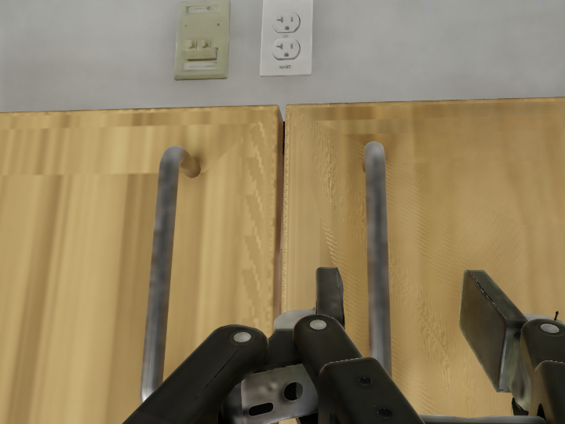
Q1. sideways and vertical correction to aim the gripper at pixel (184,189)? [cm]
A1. Left by 8.8 centimetres, up by 1.9 centimetres

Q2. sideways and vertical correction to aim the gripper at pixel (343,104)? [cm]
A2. Left by 1.3 centimetres, up by 5.7 centimetres

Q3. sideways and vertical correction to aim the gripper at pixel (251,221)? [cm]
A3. Left by 5.6 centimetres, up by 0.7 centimetres

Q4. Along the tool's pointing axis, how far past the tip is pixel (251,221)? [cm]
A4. About 5.9 centimetres

